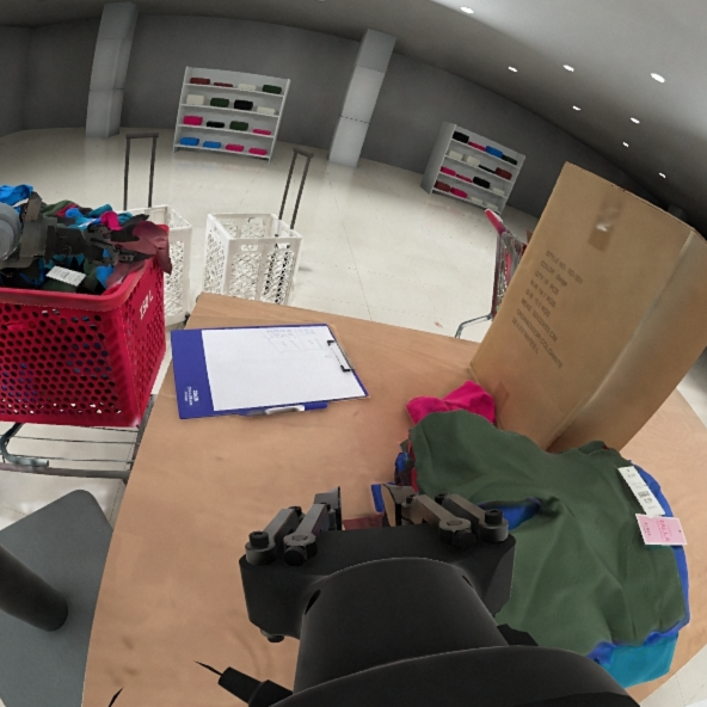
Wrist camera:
how far away is the red shopping cart near (137, 405) from the camera in this shot
Roughly is fine.

81 centimeters

camera distance: pixel (563, 387) less than the blue clipboard near (319, 366)? (yes/no)

yes

Say the depth of the brown cardboard box near (575, 361). Roughly is fine.

55 centimeters

Checking: how far is pixel (62, 472) from my camera right now? Roughly is fine.

88 centimeters

Tell me if pixel (424, 442) is beyond 82 centimeters from the camera. (yes/no)

no

